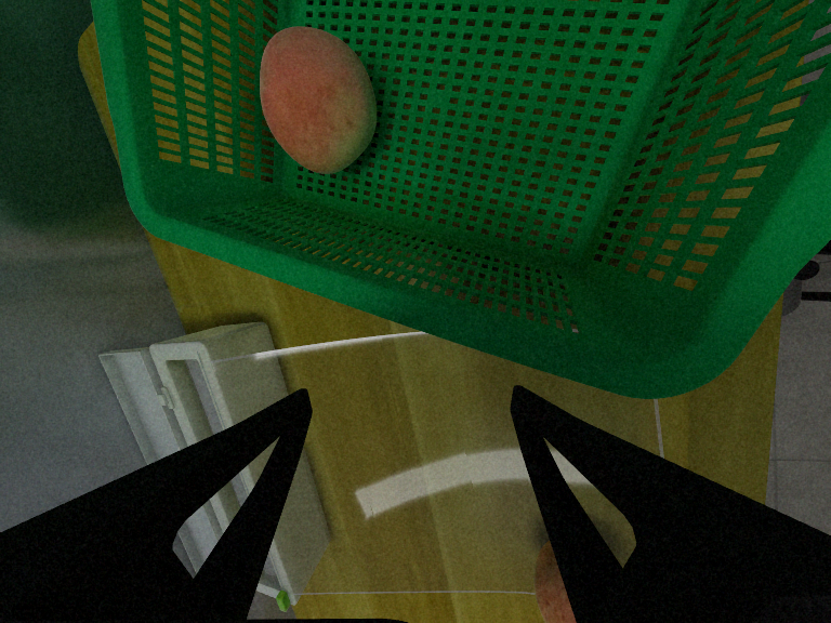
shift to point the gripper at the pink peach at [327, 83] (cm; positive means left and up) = 4.9, 14.1
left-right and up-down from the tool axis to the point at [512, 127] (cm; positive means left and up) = -7.1, 12.7
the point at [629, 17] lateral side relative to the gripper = right
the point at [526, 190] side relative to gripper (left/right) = right
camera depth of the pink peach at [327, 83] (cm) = 15.0
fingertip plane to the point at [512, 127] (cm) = 13.4
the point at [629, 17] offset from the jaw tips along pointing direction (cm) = 12.8
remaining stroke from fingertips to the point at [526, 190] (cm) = 12.3
